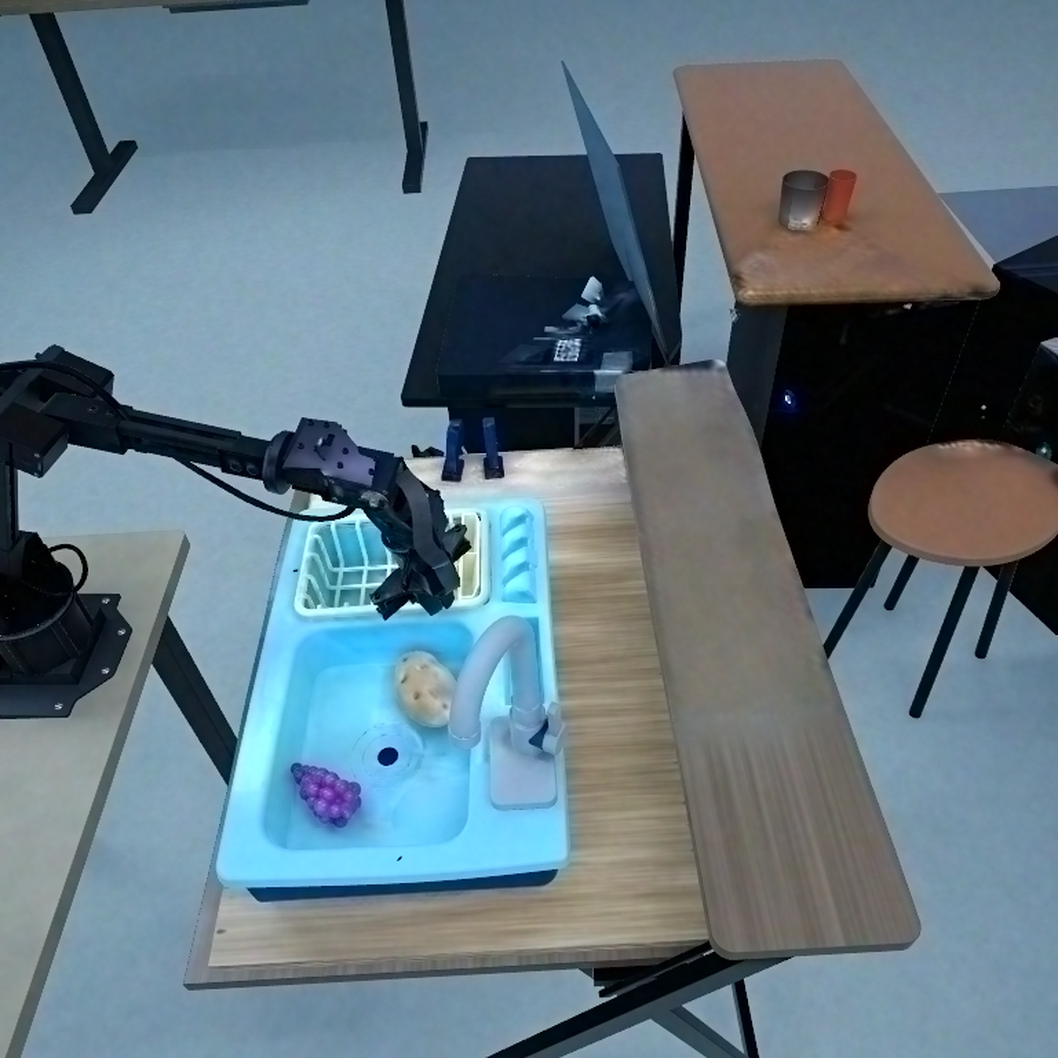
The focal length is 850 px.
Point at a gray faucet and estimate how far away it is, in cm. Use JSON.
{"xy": [515, 785], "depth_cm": 64.8}
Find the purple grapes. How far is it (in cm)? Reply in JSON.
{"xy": [327, 803], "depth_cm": 67.8}
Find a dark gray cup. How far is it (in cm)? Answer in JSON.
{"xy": [795, 200], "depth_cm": 145.1}
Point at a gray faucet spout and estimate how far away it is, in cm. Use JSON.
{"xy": [535, 730], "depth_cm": 64.1}
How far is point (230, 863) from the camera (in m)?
0.626
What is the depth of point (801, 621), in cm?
73.9
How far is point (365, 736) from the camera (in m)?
0.763
